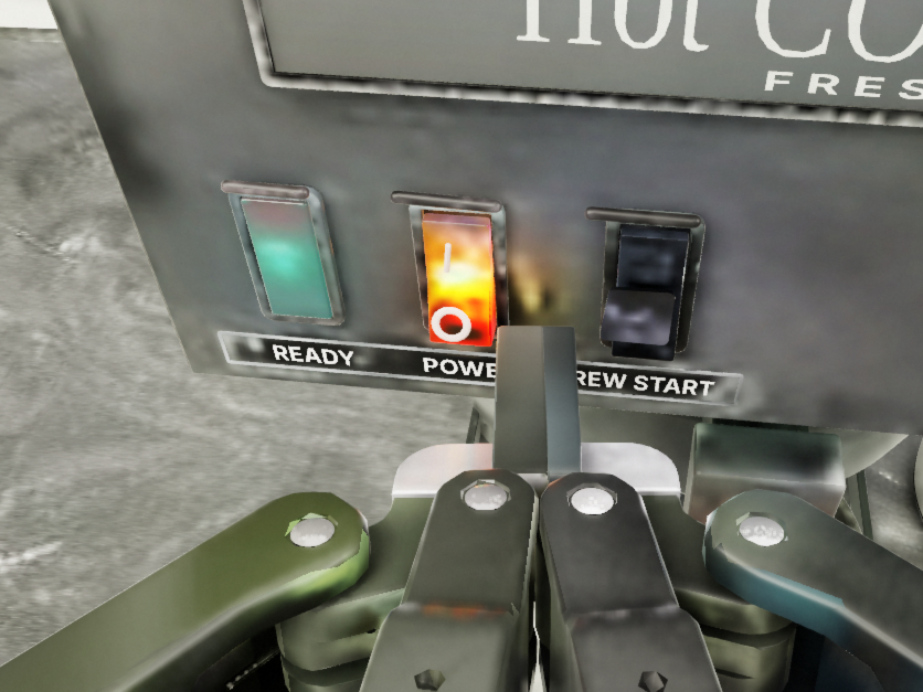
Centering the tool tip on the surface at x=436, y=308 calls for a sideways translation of 0.016 m left.
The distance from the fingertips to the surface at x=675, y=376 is 0.028 m.
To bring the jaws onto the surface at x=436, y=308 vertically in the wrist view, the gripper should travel 0.011 m up.
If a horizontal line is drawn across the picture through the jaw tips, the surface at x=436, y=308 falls above it.
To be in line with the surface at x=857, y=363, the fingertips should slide 0.053 m right.
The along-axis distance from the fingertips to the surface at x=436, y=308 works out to 0.006 m.
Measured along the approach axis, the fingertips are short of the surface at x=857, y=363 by 0.007 m.
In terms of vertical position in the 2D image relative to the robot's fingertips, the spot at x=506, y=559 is further down.
